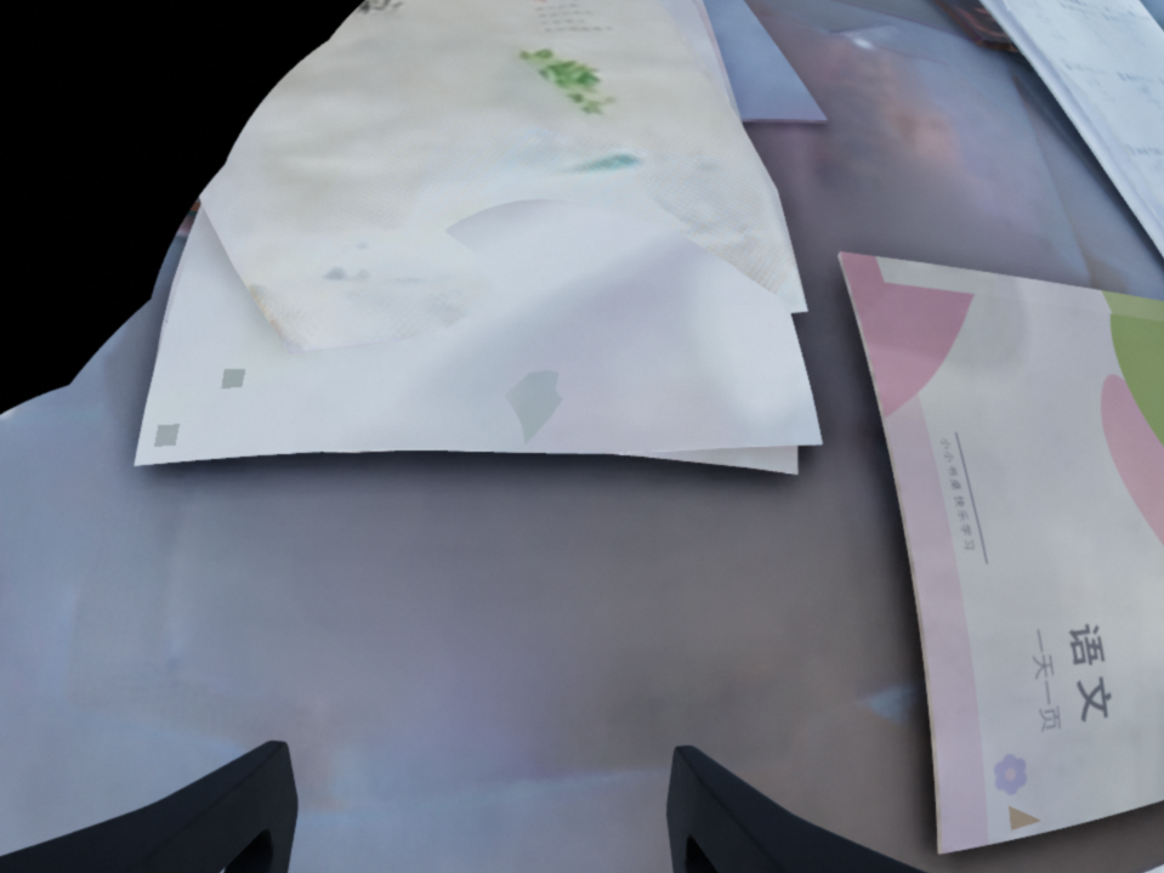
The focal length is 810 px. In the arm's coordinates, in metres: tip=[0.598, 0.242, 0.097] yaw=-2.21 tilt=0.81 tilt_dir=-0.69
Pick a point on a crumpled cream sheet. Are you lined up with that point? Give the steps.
Crumpled cream sheet: at (376, 196)
Going straight down, the gripper lands at: (479, 813)
Gap right in the image ~ -0.039 m
Gap up in the image ~ 0.193 m
Image right, in the arm's axes = (cos(yaw), sin(yaw)) = (cos(-2.21), sin(-2.21)) = (-0.597, -0.803)
Image up, in the arm's axes = (-sin(yaw), cos(yaw)) = (0.803, -0.597)
Move = gap right * image right + gap up * image up = -0.039 * (-0.597, -0.803) + 0.193 * (0.803, -0.597) = (0.178, -0.084) m
New position = tip + move = (0.598, 0.242) + (0.178, -0.084) = (0.776, 0.158) m
Distance to move = sqrt(0.178**2 + (-0.084)**2) = 0.197 m
Lined up (within 0.02 m)? 0.197 >= 0.02, so no
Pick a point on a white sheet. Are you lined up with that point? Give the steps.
White sheet: at (588, 272)
Going straight down, the gripper lands at: (479, 813)
Gap right in the image ~ 0.031 m
Gap up in the image ~ 0.160 m
Image right, in the arm's axes = (cos(yaw), sin(yaw)) = (cos(-2.21), sin(-2.21)) = (-0.597, -0.803)
Image up, in the arm's axes = (-sin(yaw), cos(yaw)) = (0.803, -0.597)
Move = gap right * image right + gap up * image up = 0.031 * (-0.597, -0.803) + 0.160 * (0.803, -0.597) = (0.110, -0.120) m
New position = tip + move = (0.598, 0.242) + (0.110, -0.120) = (0.708, 0.122) m
Distance to move = sqrt(0.110**2 + (-0.120)**2) = 0.163 m
Lined up (within 0.02 m)? 0.163 >= 0.02, so no
